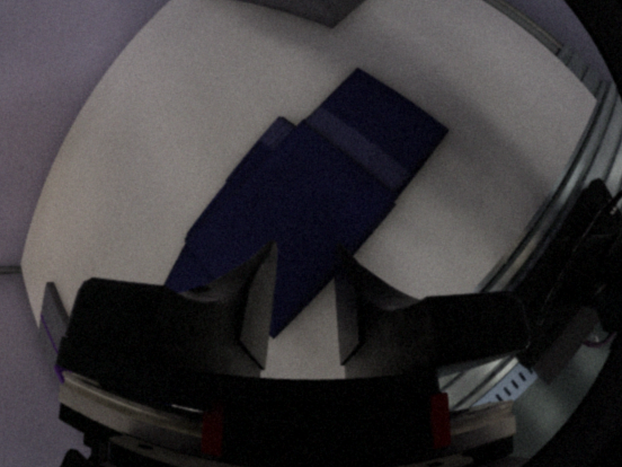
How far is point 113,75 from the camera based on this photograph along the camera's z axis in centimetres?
36.1

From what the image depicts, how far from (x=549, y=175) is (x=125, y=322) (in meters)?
0.326

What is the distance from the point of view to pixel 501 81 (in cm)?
20.8

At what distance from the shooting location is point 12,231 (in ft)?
1.304

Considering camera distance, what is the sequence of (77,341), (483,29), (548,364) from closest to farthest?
(77,341) < (548,364) < (483,29)

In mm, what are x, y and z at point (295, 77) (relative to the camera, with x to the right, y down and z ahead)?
(-17, -174, 263)

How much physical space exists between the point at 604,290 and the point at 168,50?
584 millimetres

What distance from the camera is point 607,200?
15.0 cm

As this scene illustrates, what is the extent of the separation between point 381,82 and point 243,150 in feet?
0.527

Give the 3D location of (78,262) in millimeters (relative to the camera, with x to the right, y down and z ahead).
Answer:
(-412, 52, 345)

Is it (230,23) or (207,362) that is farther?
(230,23)

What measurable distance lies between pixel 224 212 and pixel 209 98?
0.517 feet

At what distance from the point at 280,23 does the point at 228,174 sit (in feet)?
0.717

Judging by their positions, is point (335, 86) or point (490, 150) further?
point (335, 86)

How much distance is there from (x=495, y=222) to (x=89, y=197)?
56.8 centimetres

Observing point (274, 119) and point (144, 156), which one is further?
point (144, 156)

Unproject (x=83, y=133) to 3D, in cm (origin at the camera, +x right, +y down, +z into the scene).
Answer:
(-45.1, -19.8, 36.9)

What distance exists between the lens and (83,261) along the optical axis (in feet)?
1.115

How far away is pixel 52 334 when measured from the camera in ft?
1.142

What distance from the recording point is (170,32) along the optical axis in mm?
328

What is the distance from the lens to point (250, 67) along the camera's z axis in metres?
0.278

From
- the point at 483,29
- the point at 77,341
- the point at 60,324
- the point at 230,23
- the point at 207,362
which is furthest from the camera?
the point at 60,324

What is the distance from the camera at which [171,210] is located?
291mm
